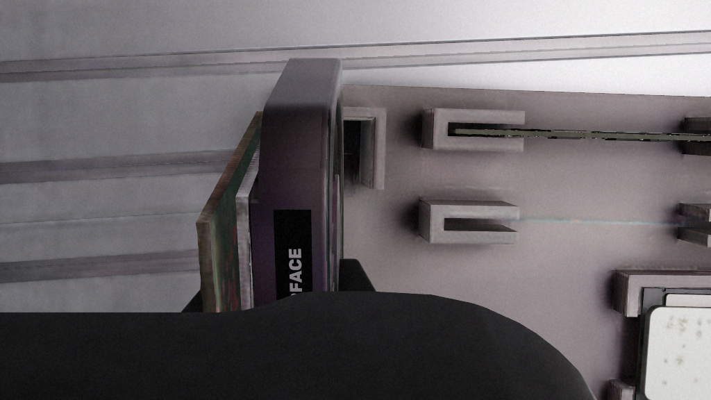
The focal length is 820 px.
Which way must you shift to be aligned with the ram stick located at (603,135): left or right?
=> right
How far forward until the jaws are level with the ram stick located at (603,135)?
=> 15.4 centimetres
